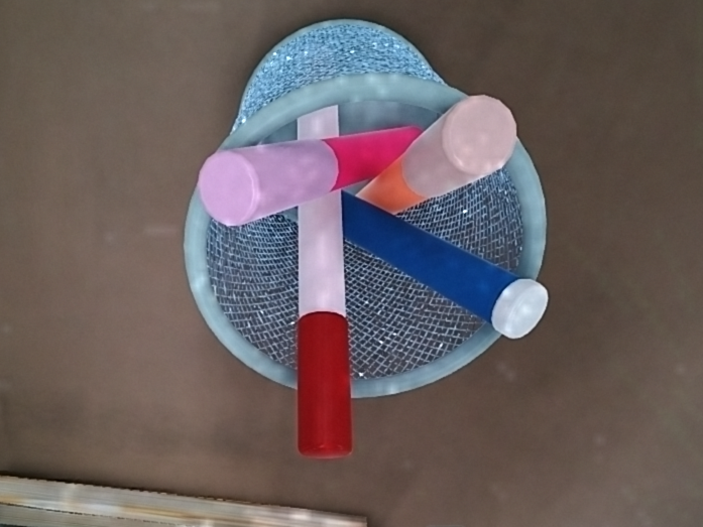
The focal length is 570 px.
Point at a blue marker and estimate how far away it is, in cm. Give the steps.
Position in the image: (377, 232)
Edges: (410, 275), (431, 233)
Span in pixels = √((431 - 410)² + (275 - 233)²) = 47 px
Real span ≈ 1.3 cm
Depth = focal length · real span / span in pixels = 570 · 1.3 / 47 = 15.8 cm
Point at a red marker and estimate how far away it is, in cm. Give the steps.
Position in the image: (321, 282)
Edges: (298, 253), (342, 252)
Span in pixels = √((342 - 298)² + (253 - 252)²) = 44 px
Real span ≈ 1.3 cm
Depth = focal length · real span / span in pixels = 570 · 1.3 / 44 = 16.8 cm
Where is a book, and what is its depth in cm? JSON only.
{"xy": [92, 526], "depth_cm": 33.3}
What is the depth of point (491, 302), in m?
0.142
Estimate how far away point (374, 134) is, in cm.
18.0
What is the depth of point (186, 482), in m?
0.358
